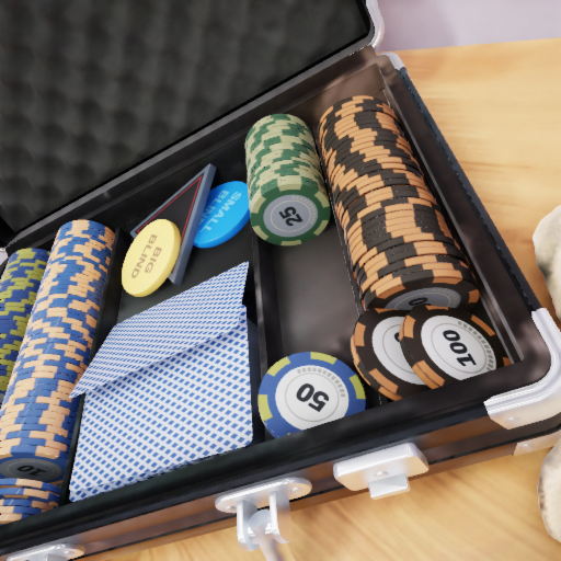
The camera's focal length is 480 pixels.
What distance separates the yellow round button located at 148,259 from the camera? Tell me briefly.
The camera is 28.1 cm from the yellow round button located at 148,259.

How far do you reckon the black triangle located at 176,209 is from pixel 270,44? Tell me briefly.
I'd say 11.1 cm.

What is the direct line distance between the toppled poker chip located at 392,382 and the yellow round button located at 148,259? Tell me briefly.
About 17.9 cm, straight-line.

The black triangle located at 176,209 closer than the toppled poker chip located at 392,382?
no

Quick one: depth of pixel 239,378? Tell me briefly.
That's 19.4 cm.

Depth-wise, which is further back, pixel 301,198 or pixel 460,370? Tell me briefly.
That would be pixel 301,198.

